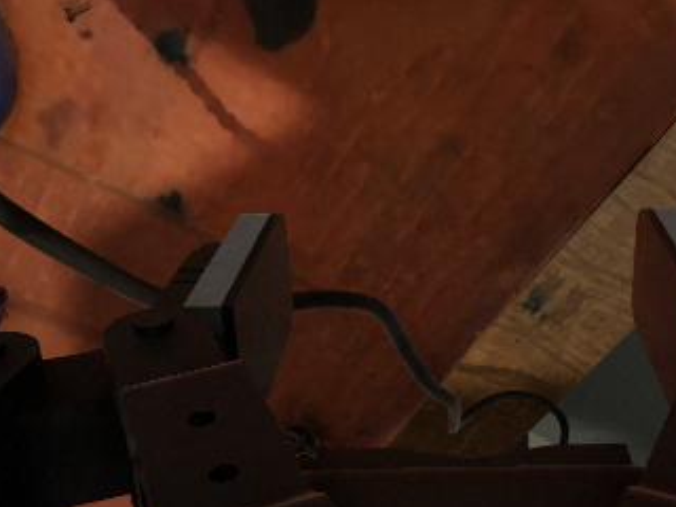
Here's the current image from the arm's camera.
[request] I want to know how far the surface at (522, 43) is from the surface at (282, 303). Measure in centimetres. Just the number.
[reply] 18.2
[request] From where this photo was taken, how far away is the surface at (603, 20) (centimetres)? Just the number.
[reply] 29.1
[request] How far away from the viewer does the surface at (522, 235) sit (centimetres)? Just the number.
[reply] 34.2
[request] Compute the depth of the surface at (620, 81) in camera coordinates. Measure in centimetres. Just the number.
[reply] 30.2
